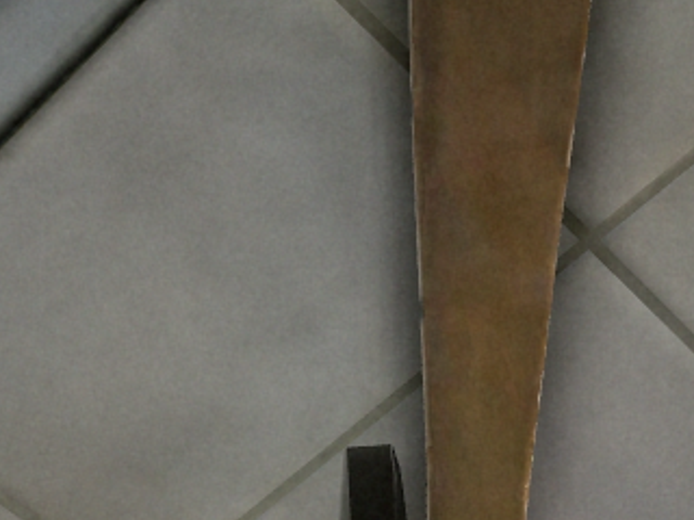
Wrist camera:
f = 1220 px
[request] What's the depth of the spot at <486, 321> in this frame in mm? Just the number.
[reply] 203
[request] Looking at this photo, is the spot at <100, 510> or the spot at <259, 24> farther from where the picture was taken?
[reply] spot at <100, 510>
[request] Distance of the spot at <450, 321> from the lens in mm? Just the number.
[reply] 203
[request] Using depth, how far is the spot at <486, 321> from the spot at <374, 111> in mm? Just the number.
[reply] 40
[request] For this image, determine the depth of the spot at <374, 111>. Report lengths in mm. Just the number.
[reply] 194
